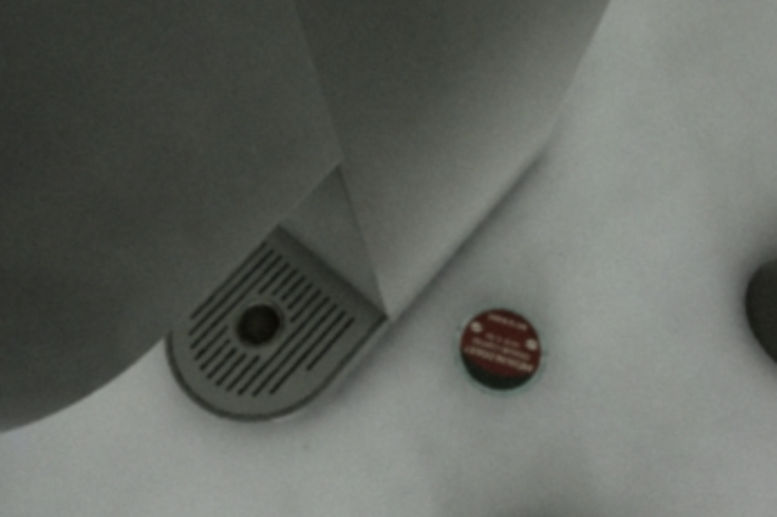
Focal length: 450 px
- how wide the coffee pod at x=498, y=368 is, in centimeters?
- Approximately 4.8 centimeters
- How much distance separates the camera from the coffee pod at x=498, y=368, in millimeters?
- Approximately 228 millimeters
